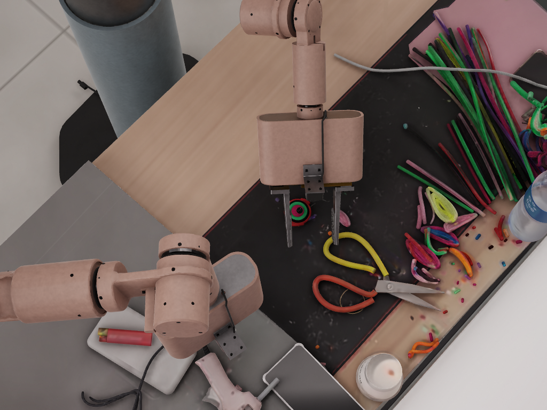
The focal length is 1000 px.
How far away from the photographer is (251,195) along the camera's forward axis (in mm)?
1571

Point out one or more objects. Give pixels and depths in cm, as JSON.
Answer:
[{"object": "scissors", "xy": [387, 285], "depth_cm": 151.6}, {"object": "pink hot glue gun", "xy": [223, 389], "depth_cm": 144.4}, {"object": "long olive-yellow strand", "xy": [494, 132], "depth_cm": 157.4}, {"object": "long green stick", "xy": [491, 152], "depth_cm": 155.9}]

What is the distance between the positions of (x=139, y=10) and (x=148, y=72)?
0.627 ft

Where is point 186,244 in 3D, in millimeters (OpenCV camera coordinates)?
(-95, 43, 1095)

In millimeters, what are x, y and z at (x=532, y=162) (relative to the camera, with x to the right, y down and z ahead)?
(406, -68, 1572)

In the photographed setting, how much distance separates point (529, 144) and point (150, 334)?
25.40 inches

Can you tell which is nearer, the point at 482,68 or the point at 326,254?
the point at 326,254

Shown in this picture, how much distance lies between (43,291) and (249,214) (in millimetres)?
510

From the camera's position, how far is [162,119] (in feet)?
5.296

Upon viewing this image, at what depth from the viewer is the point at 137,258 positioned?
1.529 m

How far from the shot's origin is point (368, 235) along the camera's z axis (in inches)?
61.02

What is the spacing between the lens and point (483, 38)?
1643 millimetres

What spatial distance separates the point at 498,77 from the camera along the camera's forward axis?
5.339ft

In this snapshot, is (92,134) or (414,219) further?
(92,134)

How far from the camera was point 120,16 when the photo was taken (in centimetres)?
156.1

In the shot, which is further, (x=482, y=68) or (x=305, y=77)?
(x=482, y=68)

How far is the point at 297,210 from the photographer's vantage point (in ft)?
5.075

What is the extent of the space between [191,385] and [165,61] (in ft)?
1.962
